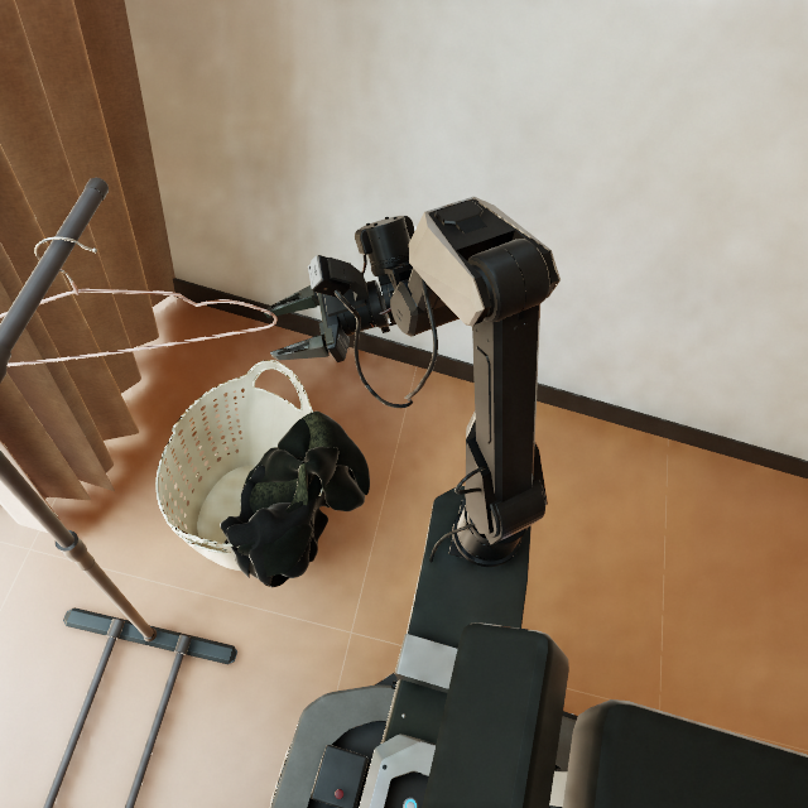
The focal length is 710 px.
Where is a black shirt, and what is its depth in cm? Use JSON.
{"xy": [239, 528], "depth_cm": 136.5}
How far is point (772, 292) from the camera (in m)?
1.492
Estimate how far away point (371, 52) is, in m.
1.226
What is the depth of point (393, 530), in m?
1.790
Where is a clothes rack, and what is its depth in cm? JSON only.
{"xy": [207, 649], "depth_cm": 157.2}
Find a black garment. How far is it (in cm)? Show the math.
Position in the image: (316, 447)
Edges: (257, 464), (365, 460)
Span in pixels = √((365 − 257)² + (464 − 460)²) = 108 px
Actual span ≈ 23.5 cm
Distance from the camera = focal length × actual span / span in pixels = 710 × 23.5 / 108 = 154.5 cm
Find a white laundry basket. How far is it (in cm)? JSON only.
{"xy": [225, 476], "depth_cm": 177.9}
